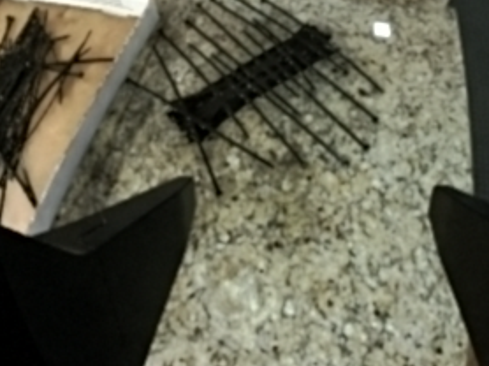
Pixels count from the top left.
Robot self-check: advance 12 centimeters in gripper direction; still short of the spot at (412, 150)?
[A] No [B] Yes
[B]
The spot at (157, 13) is the target. How far do I shift sideways and vertically to align?
[A] left 17.6 centimeters, down 4.4 centimeters [B] right 17.6 centimeters, down 4.4 centimeters [C] left 17.6 centimeters, up 4.4 centimeters [D] right 17.6 centimeters, up 4.4 centimeters
[C]
Looking down from my wrist, is the spot at (412, 150) off to my left?
[A] No [B] Yes
[A]
Quick one: depth of the spot at (88, 157)?
[A] 38.8 centimeters [B] 9.2 centimeters [C] 79.9 centimeters [D] 18.8 centimeters
[A]
How much do the fingers need to go left or right to get in line with the spot at (88, 157)?
[A] right 22.0 centimeters [B] left 22.0 centimeters
[B]
How far is it, along the gripper's heading, from the fingertips to the spot at (157, 13)?
[A] 39.5 centimeters [B] 294.8 centimeters [C] 150.9 centimeters [D] 77.2 centimeters
[A]
